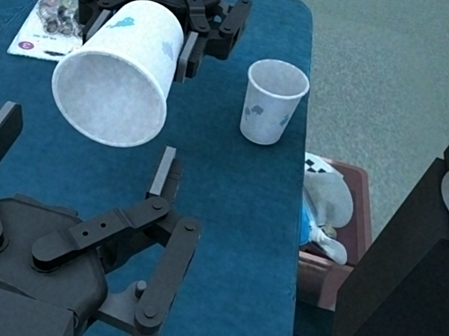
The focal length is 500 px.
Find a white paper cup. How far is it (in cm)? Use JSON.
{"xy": [131, 107], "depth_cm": 35.0}
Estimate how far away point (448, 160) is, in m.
0.65
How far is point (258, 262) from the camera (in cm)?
50.5
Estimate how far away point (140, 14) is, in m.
0.33
